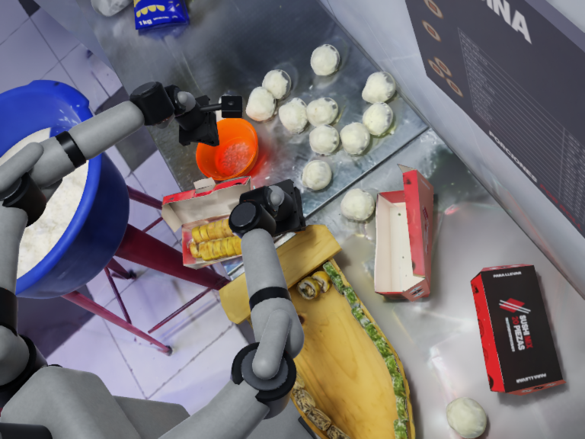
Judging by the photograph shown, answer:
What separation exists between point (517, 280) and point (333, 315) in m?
0.355

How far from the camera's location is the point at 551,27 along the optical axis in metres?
0.540

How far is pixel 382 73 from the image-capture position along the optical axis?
137.9 cm

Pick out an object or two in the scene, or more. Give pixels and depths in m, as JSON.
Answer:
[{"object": "rice ball", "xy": [356, 202], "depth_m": 1.286}, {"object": "stool", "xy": [141, 242], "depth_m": 1.792}, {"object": "empty open red box", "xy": [394, 277], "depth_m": 1.262}]

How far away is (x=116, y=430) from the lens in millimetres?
847

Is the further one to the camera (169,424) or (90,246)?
(90,246)

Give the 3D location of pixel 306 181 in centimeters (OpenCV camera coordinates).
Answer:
(3.2, -8.4, 136.4)

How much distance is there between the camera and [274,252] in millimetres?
963

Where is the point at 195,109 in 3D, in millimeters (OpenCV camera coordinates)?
(-190, -216, 1193)

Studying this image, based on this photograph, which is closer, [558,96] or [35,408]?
[558,96]

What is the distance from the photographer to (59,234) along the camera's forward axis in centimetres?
159.9

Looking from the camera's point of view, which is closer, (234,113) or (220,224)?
(234,113)

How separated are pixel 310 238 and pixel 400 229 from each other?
0.197 m

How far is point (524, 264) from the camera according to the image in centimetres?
114.2

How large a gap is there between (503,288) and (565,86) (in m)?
0.582

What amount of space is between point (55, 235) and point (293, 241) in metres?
0.709

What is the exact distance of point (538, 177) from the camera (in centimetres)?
87.7

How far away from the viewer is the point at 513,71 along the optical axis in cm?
69.0
